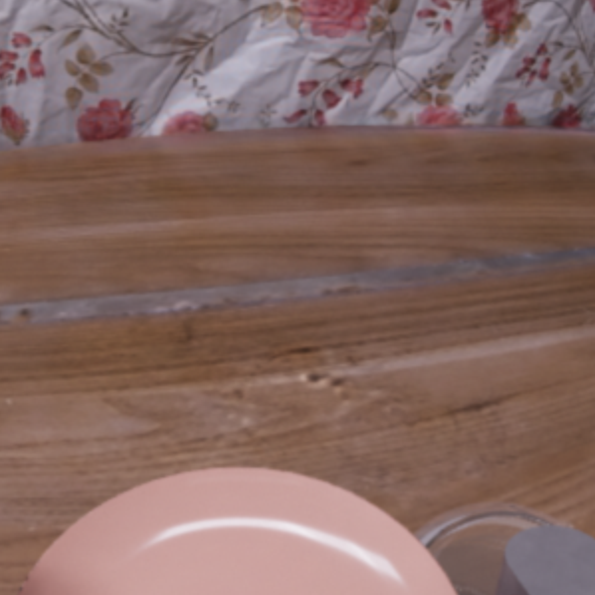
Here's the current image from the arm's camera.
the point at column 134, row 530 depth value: 0.120 meters
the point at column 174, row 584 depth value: 0.114 meters
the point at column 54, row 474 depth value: 0.259 meters
